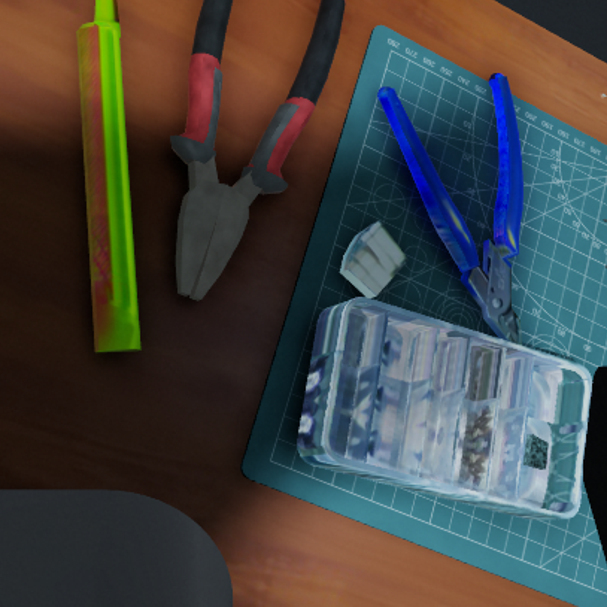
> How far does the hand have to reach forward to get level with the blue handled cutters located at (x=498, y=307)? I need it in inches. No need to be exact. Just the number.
15
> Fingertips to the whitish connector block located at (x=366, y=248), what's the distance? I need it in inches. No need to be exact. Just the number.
16
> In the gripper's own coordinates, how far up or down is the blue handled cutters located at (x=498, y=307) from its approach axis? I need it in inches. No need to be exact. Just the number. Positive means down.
5
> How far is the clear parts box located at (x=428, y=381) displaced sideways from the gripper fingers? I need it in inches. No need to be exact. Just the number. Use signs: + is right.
4
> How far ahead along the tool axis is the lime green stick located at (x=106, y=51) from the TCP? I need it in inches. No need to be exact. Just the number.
15
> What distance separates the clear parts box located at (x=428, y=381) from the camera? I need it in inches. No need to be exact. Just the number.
20
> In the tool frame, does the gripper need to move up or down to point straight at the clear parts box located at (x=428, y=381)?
down
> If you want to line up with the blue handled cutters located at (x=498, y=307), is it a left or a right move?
right
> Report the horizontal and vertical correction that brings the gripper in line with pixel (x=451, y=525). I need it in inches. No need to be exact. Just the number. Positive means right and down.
[4, 9]
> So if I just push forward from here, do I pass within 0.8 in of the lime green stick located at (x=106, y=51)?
No.
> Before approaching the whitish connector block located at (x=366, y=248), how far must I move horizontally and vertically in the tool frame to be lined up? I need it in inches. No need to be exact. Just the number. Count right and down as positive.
[3, 4]
